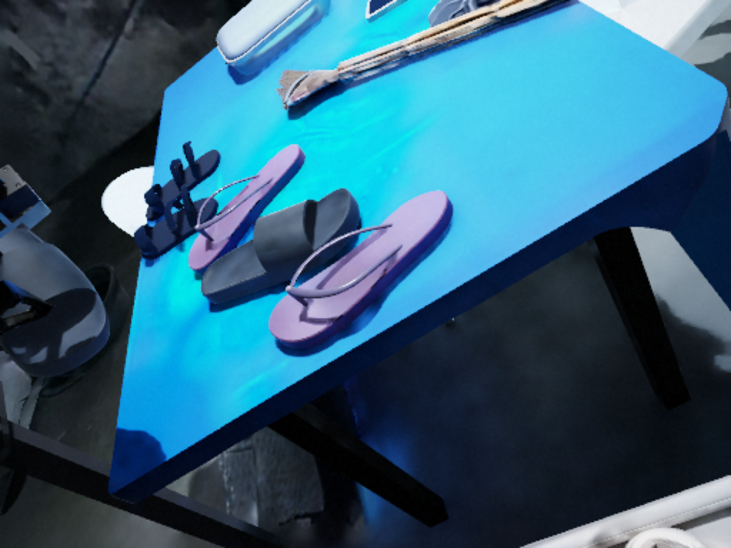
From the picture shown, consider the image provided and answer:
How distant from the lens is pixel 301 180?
86.1 cm

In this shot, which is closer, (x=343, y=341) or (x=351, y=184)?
(x=343, y=341)

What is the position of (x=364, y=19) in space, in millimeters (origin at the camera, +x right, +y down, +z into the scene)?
(-1, -505, 1102)

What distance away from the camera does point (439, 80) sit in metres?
0.816

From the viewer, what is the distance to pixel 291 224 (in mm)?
700

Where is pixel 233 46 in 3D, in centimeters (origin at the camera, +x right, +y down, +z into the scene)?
(-28.9, -49.8, 121.6)

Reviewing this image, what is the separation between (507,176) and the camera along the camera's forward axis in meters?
0.619

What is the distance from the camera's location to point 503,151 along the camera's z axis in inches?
25.45

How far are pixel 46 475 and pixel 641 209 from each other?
3.412 ft

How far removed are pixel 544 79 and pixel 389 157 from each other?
22.0 cm

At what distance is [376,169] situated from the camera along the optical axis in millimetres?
768

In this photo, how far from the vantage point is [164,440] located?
67.1 centimetres

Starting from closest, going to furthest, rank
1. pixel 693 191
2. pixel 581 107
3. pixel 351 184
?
pixel 693 191 → pixel 581 107 → pixel 351 184

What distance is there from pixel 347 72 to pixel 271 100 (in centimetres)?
23.6

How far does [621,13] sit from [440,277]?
1.032 metres

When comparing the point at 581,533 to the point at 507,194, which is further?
the point at 507,194

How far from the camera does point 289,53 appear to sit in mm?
1219

